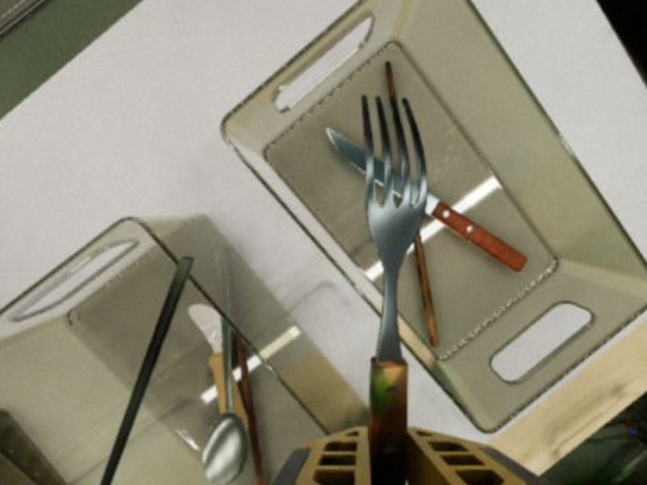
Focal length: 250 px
### In its own camera frame, must the tool tip rise or drop to point straight at the brown wooden chopstick at (427, 290)?
up

### How far must the jaws travel forward to reach the level of the steel spoon at (229, 442), in centimetres? Leave out the unit.
10.6

### Can you confirm the black chopstick at (113, 463) lies to the right of the end effector? Answer yes or no.
No.

### Could you tell me the side and height adjustment to line the gripper up with the utensil at (207, 326), in centimetres? Leave out the unit. Count left and down as positive.
[13.9, -1.5]

### Which way and how far, on each of its three axes, should the hand travel to reach the knife at (476, 239), in centimetres? Leave out the unit. Positive means left and down and forward.
[-9.4, -9.1, 10.2]

### Where does the brown wooden chopstick at (427, 290) sit laterally compared with the fingertips, in centimetres? Leave out the unit. Use signs: + is left.
-5.3

### I'm the arm. In my wrist camera, how far is the steel spoon at (229, 442) above or below where I'm pointing, in centimetres? Leave out the unit. Positive means down.
7.9

### What direction, left or right, puts the gripper in line with the steel spoon at (229, 442)?
left

